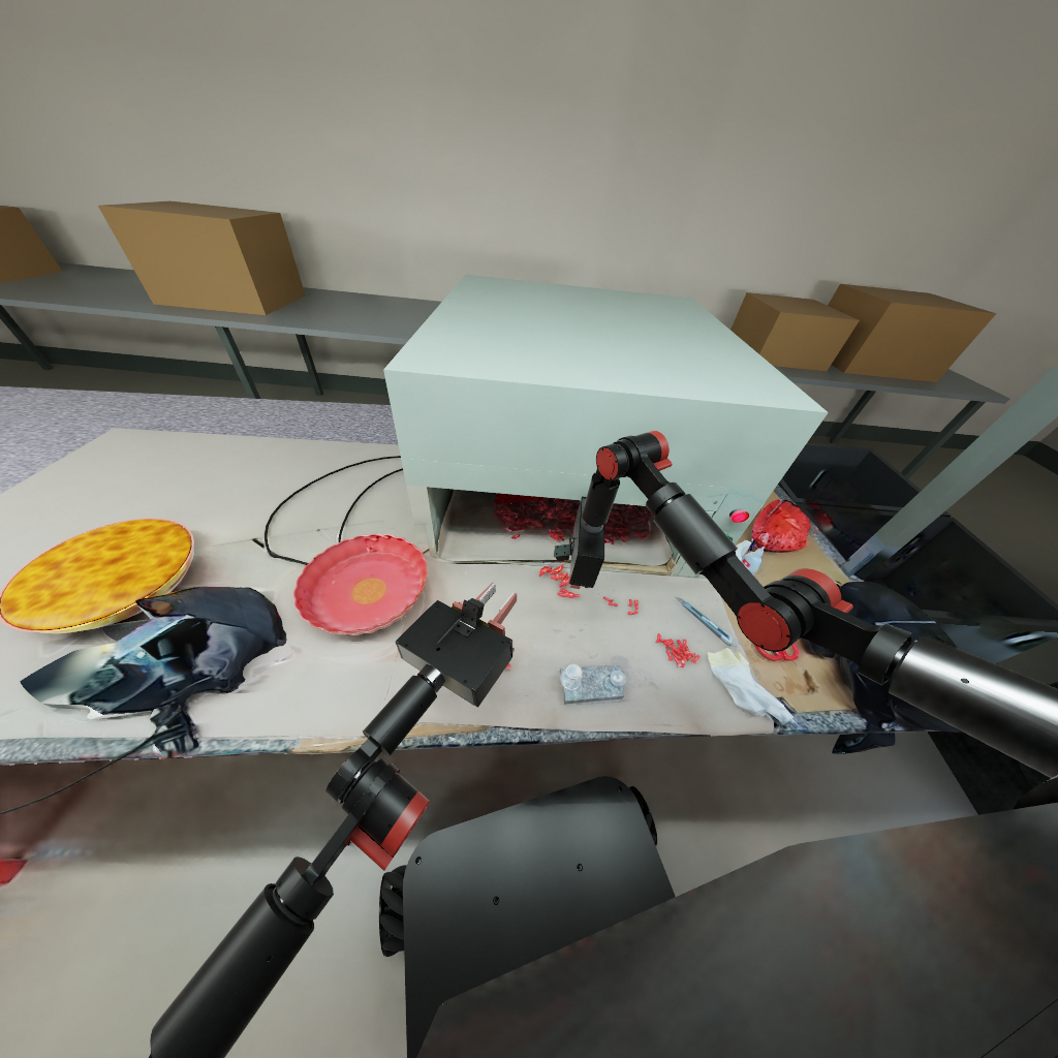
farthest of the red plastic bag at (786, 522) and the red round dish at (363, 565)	The red plastic bag.
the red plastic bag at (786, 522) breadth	16 cm.
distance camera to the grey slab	66 cm.
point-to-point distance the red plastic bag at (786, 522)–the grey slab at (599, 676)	70 cm.
